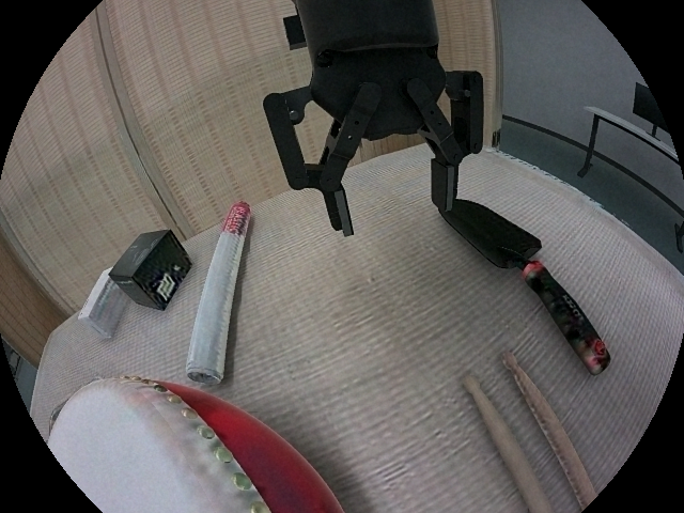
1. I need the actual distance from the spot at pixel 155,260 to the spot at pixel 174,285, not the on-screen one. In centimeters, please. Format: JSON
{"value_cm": 5.5}
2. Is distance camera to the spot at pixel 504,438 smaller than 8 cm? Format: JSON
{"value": false}
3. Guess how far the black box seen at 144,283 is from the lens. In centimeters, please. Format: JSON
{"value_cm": 26.3}
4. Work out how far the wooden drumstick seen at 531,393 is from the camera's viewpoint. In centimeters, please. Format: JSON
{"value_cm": 12.8}
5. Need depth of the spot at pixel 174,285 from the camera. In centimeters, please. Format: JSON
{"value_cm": 31.9}
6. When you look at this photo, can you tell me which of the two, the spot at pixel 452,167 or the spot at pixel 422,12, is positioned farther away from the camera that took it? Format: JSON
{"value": "spot at pixel 452,167"}
